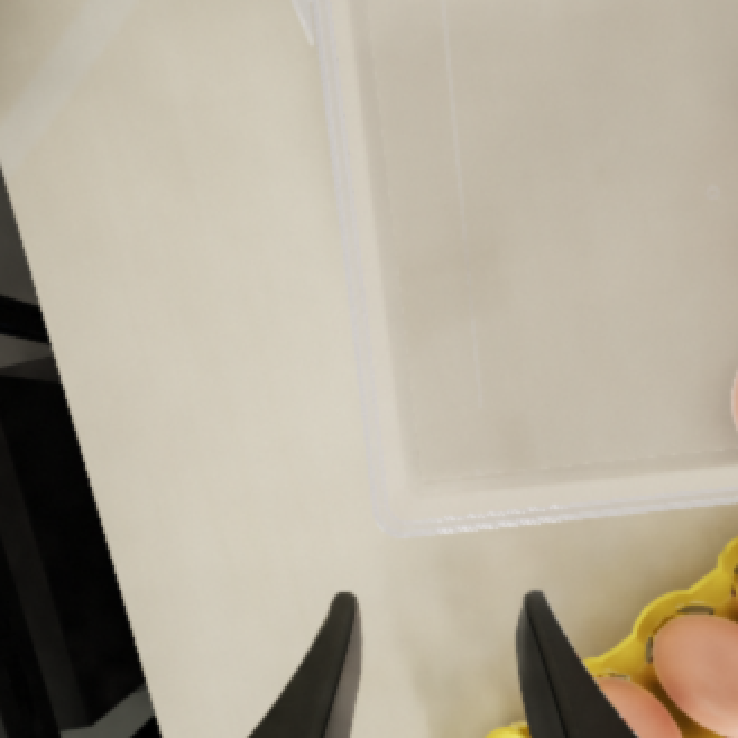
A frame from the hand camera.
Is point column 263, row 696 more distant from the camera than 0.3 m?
No.
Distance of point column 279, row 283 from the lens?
The camera's distance to point column 279, row 283 comes out to 0.248 m.
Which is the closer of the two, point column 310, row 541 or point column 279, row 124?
Looking at point column 310, row 541 and point column 279, row 124, the camera sits closer to point column 310, row 541.
